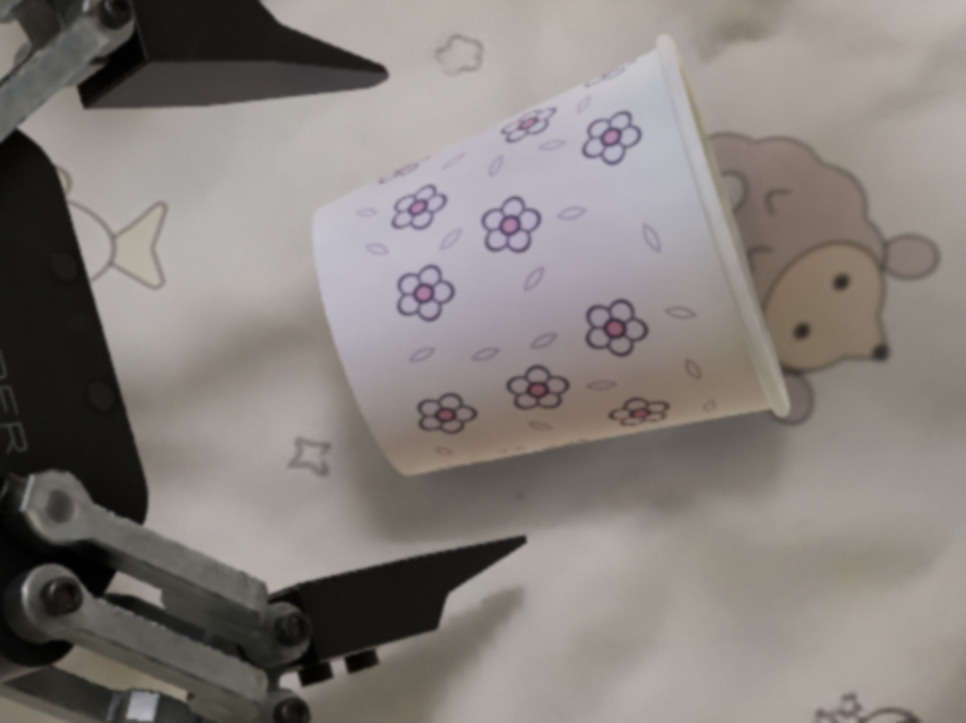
width across the pale pink patterned paper cup near x=474, y=282: 2.9 inches
